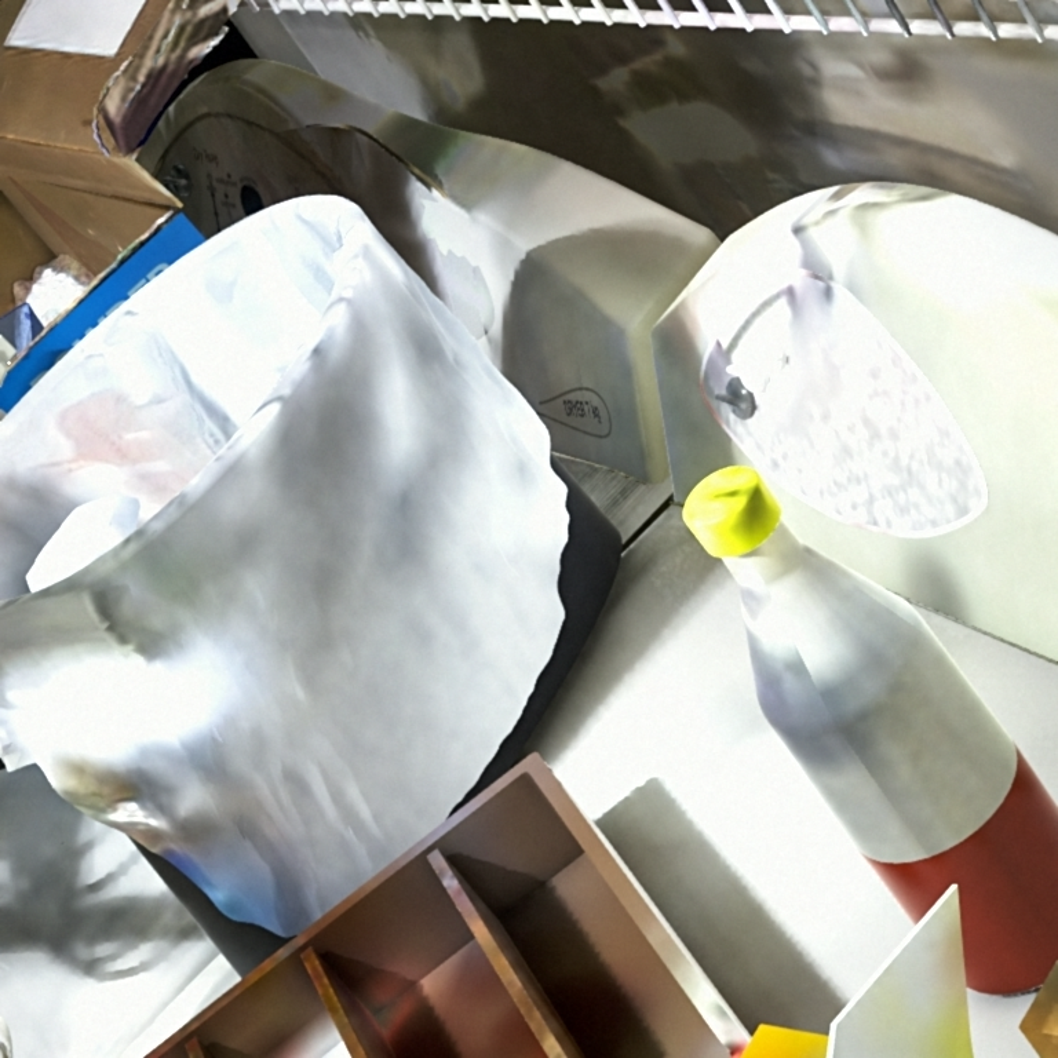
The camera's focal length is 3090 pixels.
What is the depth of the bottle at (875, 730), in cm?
116.7
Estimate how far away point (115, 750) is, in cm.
138.4
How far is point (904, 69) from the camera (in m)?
1.96
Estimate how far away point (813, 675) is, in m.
1.13
